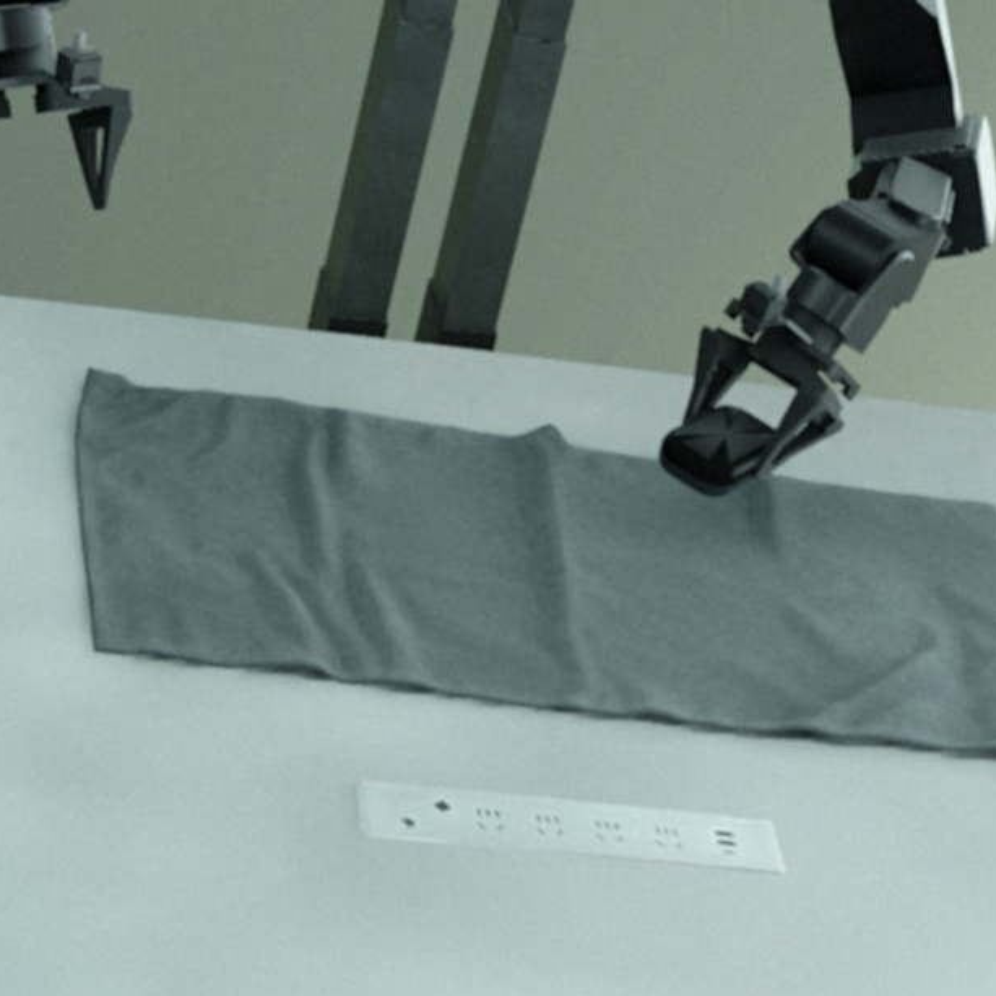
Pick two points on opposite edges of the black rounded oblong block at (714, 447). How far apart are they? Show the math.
Real size: about 6.6 cm
Opposite edges: (674, 427), (754, 467)
Apparent size = sqrt((754 - 674)^2 + (467 - 427)^2) = 89 px
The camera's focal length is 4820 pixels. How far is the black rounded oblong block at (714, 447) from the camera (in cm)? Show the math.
Distance = focal length * real size / apparent size = 4820 * 6.6 / 89 = 357.4 cm
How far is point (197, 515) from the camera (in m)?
3.466
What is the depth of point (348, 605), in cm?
342.2
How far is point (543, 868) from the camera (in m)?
3.234
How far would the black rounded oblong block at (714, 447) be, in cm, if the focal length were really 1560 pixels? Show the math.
Distance = focal length * real size / apparent size = 1560 * 6.6 / 89 = 115.7 cm
